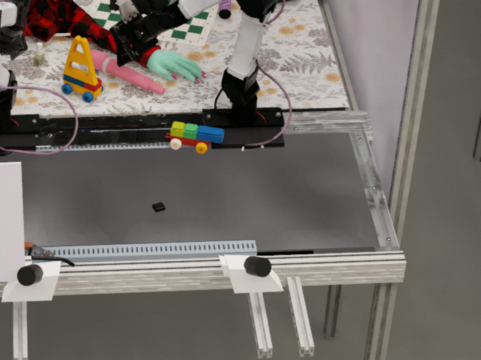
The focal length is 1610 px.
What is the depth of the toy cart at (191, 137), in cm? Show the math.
Actual size ≈ 14.2 cm
Endpoints: (166, 134), (221, 142)
Apparent size = √((221 - 166)² + (142 - 134)²) = 56 px
Distance from the camera = focal length · actual size / apparent size = 1610 · 14.2 / 56 = 408.2 cm
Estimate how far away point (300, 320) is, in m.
3.51
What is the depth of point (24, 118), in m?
4.00
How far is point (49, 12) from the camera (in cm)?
428.0
